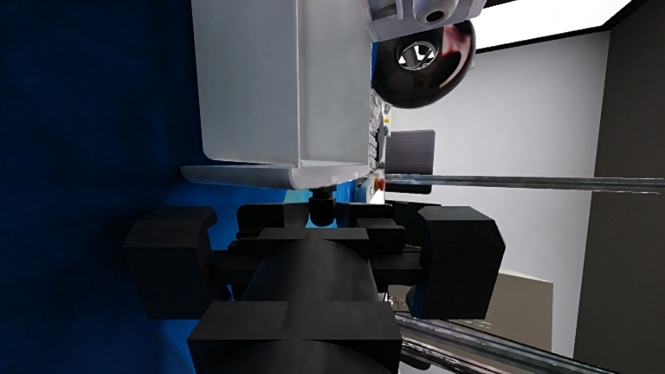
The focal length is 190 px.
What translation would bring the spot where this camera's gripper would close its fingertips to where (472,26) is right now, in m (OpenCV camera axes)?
(0.321, -0.378, 0.239)

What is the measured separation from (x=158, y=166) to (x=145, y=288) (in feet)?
0.226

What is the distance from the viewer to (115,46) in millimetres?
101

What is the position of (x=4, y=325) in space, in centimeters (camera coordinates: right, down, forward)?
(-13.5, 5.7, 7.9)

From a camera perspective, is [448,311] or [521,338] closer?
[448,311]

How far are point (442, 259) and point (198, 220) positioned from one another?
0.118m

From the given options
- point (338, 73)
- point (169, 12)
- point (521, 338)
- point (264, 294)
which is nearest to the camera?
point (264, 294)

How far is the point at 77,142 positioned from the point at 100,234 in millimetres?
47

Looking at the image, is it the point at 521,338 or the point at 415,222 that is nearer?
the point at 415,222

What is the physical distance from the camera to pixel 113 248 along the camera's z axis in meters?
0.105

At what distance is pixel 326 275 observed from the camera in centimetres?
6.2

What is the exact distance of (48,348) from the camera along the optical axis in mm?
88

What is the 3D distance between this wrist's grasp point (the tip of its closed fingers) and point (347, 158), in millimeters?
82

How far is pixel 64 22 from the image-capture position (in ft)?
0.286

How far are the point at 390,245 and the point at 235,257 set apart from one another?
85 mm

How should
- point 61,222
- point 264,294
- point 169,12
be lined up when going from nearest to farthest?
point 264,294 → point 61,222 → point 169,12

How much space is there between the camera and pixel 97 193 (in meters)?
0.098

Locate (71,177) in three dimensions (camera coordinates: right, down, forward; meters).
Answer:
(-0.124, -0.005, 0.091)

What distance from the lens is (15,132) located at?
79 mm

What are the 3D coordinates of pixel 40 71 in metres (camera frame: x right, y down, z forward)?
(-0.127, -0.050, 0.083)

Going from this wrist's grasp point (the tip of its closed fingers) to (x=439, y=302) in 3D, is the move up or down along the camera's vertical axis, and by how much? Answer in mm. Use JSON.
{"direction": "down", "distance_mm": 40}

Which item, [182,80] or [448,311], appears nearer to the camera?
[448,311]

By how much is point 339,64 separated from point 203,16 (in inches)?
5.94

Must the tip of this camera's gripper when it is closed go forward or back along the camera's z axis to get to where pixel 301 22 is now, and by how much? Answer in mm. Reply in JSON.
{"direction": "forward", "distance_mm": 48}

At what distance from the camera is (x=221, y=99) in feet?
0.399

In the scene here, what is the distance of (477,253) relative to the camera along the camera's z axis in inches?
3.49

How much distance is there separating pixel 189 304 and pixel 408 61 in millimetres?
733
